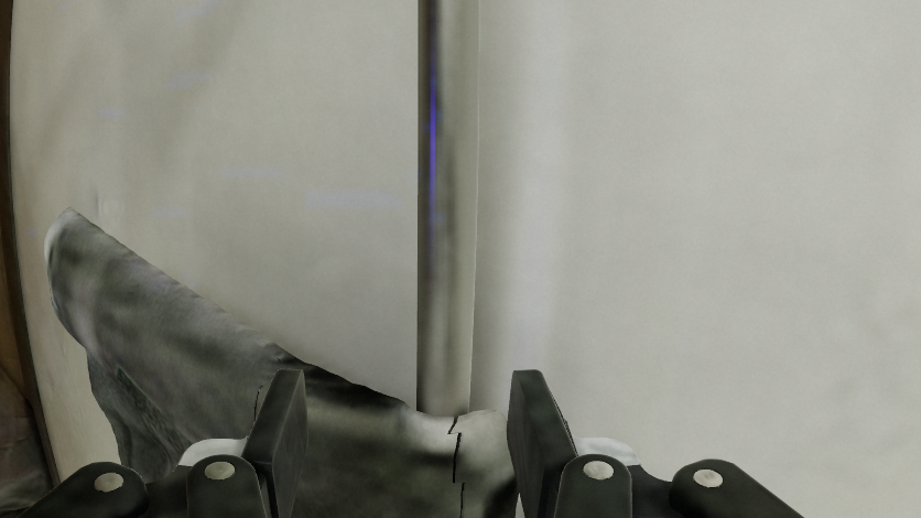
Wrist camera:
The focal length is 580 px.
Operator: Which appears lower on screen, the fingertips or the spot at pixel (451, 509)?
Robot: the spot at pixel (451, 509)
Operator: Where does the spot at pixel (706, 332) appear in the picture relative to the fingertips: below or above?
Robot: above
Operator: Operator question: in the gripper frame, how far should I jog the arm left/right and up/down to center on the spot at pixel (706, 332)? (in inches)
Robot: right by 4.8 inches, then down by 0.9 inches
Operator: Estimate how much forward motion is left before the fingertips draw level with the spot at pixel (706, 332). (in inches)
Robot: 3.0 inches
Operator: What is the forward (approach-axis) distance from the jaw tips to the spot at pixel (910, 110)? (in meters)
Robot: 0.036 meters
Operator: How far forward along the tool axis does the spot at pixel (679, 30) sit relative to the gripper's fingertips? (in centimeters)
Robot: 9.7 centimeters
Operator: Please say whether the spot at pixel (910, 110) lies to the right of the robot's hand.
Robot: yes
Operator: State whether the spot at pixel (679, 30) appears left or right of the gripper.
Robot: right
